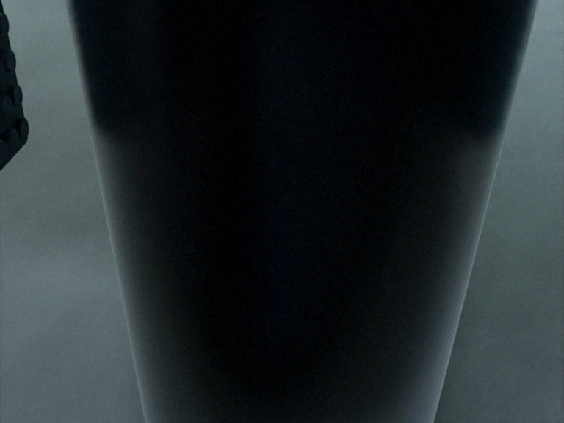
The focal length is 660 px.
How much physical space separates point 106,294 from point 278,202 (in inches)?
4.52

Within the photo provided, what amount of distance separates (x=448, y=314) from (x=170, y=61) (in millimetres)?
55

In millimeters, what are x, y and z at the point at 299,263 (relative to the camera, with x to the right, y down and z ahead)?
(2, 6, 75)

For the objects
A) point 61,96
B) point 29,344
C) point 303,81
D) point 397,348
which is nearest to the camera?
point 303,81

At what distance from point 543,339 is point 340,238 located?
110 mm

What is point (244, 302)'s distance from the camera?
0.261ft

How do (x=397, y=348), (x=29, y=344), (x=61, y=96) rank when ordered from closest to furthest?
1. (x=397, y=348)
2. (x=29, y=344)
3. (x=61, y=96)

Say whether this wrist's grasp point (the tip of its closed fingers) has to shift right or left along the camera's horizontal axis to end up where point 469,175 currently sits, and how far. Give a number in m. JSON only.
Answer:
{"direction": "right", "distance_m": 0.019}

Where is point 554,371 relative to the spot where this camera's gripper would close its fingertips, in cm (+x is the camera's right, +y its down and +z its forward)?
(6.0, 6.3, 4.6)

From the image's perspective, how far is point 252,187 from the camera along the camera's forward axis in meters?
0.069

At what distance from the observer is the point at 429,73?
0.208 ft

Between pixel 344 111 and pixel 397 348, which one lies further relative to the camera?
pixel 397 348

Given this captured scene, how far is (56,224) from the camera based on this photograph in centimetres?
19.6

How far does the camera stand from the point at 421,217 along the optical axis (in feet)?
0.247

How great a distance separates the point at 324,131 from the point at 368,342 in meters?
0.033

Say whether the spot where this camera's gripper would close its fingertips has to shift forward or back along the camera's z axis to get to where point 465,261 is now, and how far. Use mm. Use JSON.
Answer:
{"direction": "back", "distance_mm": 19}

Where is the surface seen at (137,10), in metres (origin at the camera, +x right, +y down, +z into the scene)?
(-0.014, -0.019, 0.062)

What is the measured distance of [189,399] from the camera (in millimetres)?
97

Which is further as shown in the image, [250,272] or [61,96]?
[61,96]

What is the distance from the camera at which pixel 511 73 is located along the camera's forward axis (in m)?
0.073

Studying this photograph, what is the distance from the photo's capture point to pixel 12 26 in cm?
31.5

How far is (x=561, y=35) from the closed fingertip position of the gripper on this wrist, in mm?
249

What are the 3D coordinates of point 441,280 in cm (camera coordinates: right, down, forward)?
(2.1, 0.9, 8.6)

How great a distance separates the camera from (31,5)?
33.7cm
